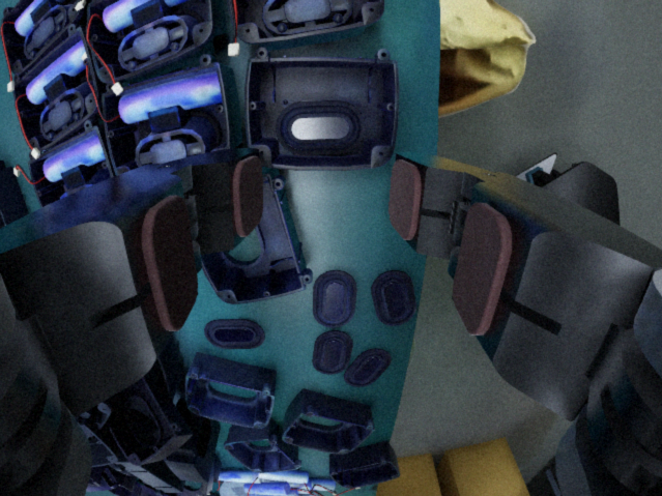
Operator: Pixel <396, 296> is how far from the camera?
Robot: Approximately 23.2 cm.
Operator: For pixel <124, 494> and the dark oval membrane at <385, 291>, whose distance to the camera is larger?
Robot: Pixel <124, 494>.
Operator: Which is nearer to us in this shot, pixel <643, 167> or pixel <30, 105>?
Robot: Pixel <30, 105>.
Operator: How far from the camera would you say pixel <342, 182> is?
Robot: Approximately 19.8 cm.
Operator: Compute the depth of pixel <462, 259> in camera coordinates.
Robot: Approximately 7.9 cm.
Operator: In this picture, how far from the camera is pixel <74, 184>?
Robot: Approximately 16.3 cm.
